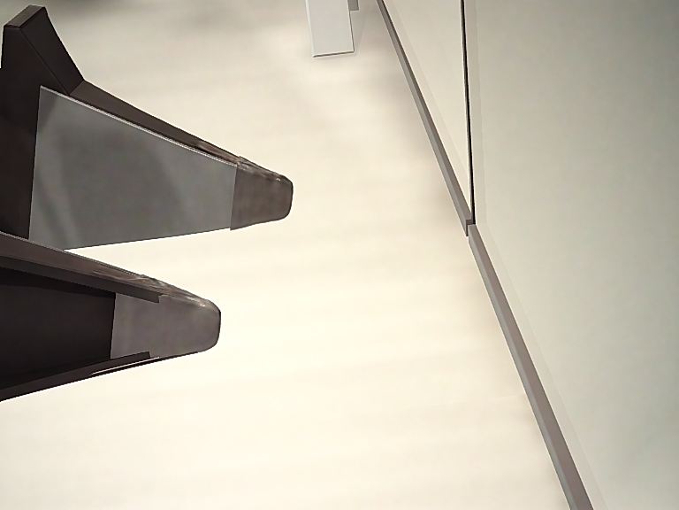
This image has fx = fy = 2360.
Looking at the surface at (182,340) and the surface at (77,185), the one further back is the surface at (77,185).
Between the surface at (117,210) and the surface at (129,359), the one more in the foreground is the surface at (129,359).
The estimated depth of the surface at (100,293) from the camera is 0.490 metres.
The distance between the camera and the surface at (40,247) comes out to 0.488 metres.
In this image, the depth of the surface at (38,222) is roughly 0.590 metres.
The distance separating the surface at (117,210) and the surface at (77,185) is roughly 0.012 metres.
